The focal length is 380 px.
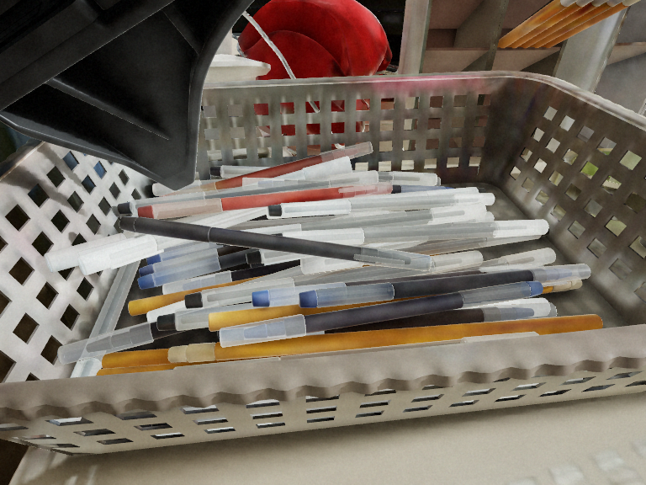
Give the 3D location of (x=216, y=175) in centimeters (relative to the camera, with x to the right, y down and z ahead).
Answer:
(-6.9, -4.3, 24.4)

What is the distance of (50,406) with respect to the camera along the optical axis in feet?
0.23

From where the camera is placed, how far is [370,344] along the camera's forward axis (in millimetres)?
151

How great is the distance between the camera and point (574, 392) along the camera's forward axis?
0.14 m

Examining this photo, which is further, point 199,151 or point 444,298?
point 199,151

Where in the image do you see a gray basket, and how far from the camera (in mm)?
(124, 397), 72 mm

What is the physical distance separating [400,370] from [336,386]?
0.01 m

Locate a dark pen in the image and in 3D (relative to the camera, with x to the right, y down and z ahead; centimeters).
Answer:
(420, 305), at (4.1, 2.6, 15.7)

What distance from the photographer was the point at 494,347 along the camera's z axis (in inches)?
3.13

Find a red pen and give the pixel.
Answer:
(238, 201)

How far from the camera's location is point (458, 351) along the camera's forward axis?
7.9cm

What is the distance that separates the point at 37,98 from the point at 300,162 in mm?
139

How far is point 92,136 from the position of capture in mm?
139

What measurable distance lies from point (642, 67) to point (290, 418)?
0.35 metres

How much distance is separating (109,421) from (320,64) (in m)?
0.31

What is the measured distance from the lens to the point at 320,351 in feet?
0.49

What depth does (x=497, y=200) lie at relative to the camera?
0.26 meters

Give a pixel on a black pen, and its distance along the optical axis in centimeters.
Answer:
[368,255], 17.0 centimeters

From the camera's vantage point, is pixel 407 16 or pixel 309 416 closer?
pixel 309 416

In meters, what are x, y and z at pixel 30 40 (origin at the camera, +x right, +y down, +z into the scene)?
(-0.072, -0.049, 0.092)

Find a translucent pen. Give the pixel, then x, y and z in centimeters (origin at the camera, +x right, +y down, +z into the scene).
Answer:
[395,233], at (3.6, -0.4, 18.9)

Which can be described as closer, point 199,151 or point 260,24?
point 199,151
